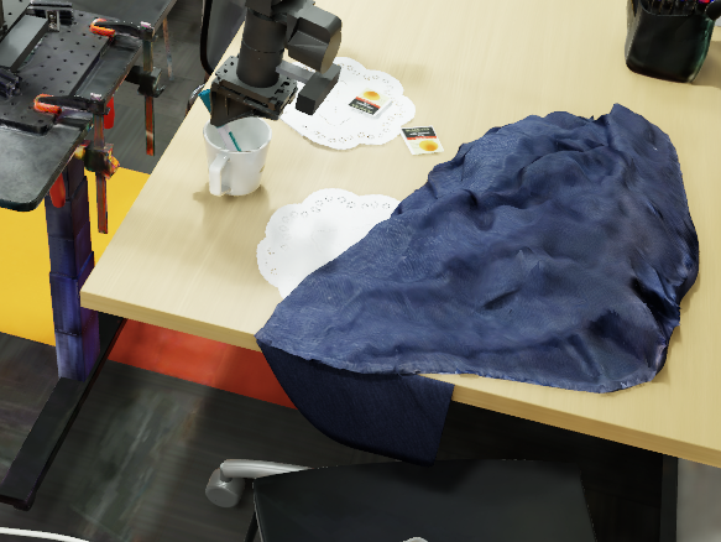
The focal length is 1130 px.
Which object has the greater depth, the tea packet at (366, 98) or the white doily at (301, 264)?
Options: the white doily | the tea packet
the tea packet
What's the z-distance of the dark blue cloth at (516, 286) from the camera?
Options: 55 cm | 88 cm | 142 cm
142 cm
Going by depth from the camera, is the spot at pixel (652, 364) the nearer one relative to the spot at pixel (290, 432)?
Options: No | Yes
Yes
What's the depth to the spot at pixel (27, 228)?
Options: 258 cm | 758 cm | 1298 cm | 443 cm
258 cm
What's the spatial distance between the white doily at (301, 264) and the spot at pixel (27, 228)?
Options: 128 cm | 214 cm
128 cm
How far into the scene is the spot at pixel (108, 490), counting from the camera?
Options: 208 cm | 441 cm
208 cm
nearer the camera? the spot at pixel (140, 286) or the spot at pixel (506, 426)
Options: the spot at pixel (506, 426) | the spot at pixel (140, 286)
the spot at pixel (140, 286)
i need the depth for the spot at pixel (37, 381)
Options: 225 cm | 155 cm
225 cm
